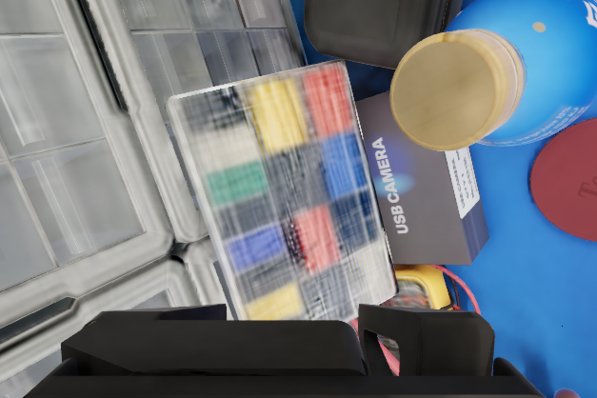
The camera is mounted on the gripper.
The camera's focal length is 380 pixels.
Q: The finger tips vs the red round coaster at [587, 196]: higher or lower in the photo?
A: Lower.
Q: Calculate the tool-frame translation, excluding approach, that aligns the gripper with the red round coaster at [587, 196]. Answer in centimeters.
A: Right 19.9 cm / up 4.6 cm.
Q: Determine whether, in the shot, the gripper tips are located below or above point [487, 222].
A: Below.
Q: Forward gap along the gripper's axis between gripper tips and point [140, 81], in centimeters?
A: 8.2 cm.
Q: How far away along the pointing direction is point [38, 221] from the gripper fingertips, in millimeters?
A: 32 mm.
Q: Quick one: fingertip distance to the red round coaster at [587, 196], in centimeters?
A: 22.3 cm.
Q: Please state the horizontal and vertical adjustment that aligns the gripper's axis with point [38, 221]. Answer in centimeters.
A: Left 13.5 cm / up 4.0 cm.
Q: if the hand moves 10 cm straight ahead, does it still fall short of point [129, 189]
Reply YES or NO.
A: NO.
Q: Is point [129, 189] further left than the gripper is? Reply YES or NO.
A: YES.
